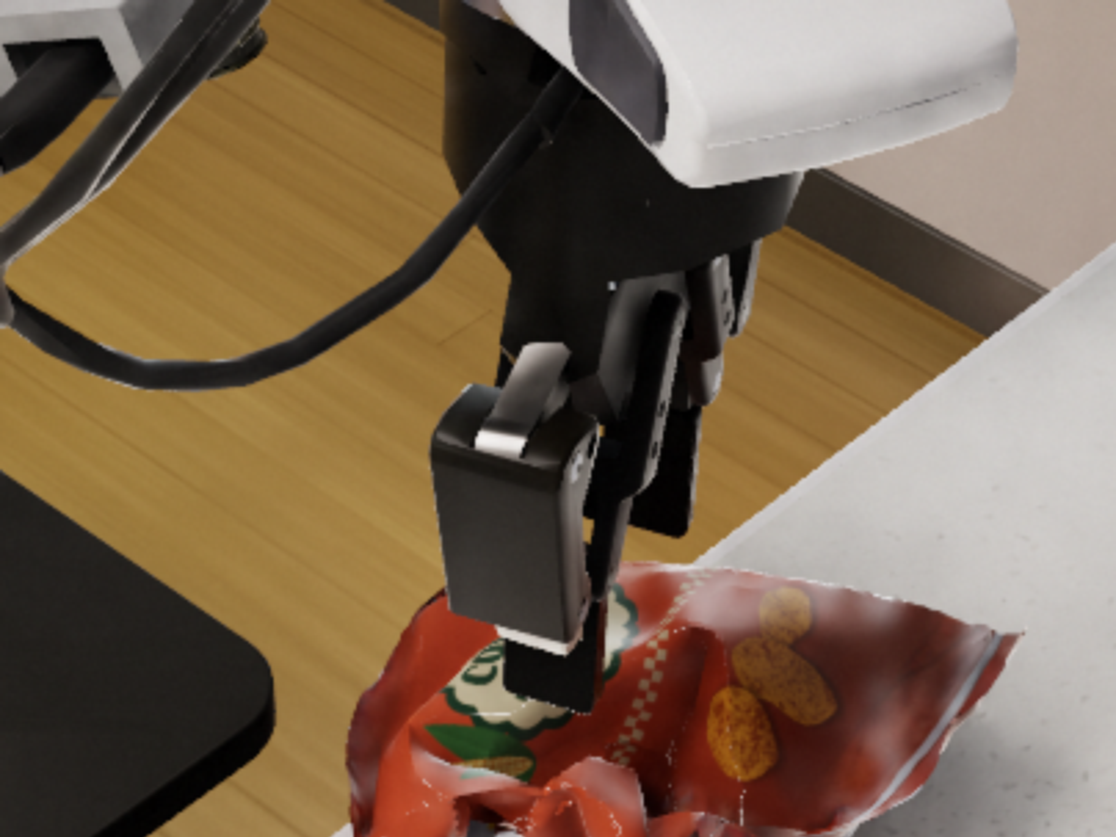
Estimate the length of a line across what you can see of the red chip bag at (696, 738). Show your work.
Real size: about 14.2 cm
Opposite edges: (345, 743), (949, 735)
Apparent size = sqrt((949 - 345)^2 + (743 - 735)^2) = 604 px
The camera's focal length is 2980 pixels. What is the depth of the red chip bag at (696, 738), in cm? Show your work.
Distance = focal length * real size / apparent size = 2980 * 14.2 / 604 = 70.1 cm
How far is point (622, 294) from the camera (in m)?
0.578
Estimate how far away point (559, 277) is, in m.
0.571
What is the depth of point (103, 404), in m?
2.124
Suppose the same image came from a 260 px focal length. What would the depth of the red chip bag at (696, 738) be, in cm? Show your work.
Distance = focal length * real size / apparent size = 260 * 14.2 / 604 = 6.1 cm
